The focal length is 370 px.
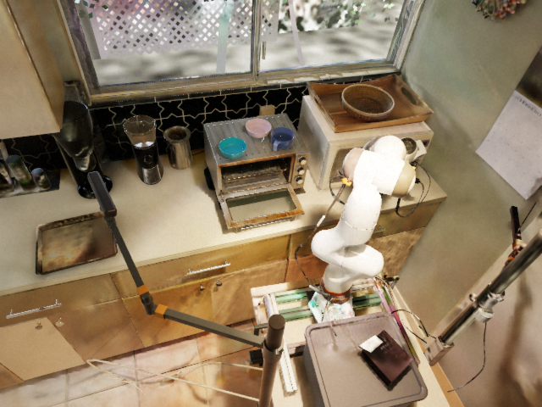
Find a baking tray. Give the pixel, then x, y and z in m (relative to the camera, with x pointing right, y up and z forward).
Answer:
[84,231], at (-0.794, -0.121, 1.567)

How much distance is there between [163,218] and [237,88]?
719mm

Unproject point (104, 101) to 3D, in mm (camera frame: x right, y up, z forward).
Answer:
(-746, 457, 1651)

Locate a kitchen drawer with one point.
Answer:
(231, 257)

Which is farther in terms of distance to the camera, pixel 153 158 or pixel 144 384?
pixel 144 384

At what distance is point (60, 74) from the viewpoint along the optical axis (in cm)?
148.5

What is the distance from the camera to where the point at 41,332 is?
1.636 m

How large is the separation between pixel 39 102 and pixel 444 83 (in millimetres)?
1698

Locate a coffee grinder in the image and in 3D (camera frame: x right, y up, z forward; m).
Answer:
(153,175), at (-0.554, 0.134, 1.741)

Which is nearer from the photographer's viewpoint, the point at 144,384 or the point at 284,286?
the point at 284,286

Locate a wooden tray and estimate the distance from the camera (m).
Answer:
[334,113], 1.750 m

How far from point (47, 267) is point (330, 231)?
1.106 m

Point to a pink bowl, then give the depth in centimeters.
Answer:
[260,131], 170.0 centimeters

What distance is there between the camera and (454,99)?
5.626 feet

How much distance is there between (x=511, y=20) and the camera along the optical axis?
1380 mm

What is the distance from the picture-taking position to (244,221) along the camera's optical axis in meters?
1.576

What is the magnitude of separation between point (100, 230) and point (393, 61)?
1763 millimetres

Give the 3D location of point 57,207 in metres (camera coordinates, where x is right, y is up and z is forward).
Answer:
(-0.956, -0.017, 1.648)

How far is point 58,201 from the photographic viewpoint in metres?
1.671

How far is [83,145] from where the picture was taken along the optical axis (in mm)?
1499

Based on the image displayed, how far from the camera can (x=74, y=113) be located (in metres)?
1.429

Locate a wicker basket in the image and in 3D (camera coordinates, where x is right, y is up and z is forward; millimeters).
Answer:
(365, 96), at (473, 537, 1847)
